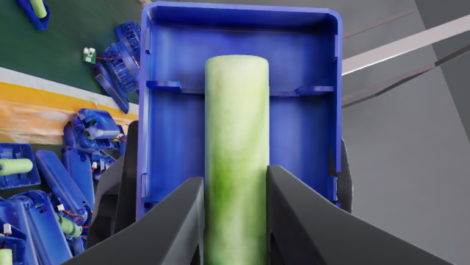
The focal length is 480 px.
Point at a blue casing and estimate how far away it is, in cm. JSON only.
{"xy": [44, 163], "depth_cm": 49.7}
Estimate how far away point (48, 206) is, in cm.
44.1
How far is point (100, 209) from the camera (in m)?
0.16
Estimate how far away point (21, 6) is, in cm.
58.1
